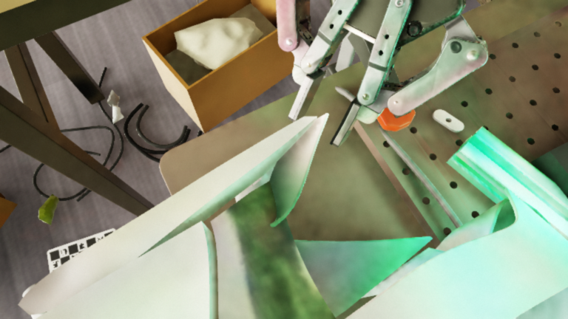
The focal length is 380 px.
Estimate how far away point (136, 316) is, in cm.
16.6
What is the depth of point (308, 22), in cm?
25.6
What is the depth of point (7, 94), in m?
0.442
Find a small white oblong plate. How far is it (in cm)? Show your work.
Location: (441, 114)
Endpoints: (434, 111), (462, 130)
Span in the image = √((462 − 434)² + (130 − 111)²) = 34 px
Physical span ≈ 2.5 cm
Depth = focal length × physical span ÷ span in the image = 380 × 2.5 ÷ 34 = 27.9 cm
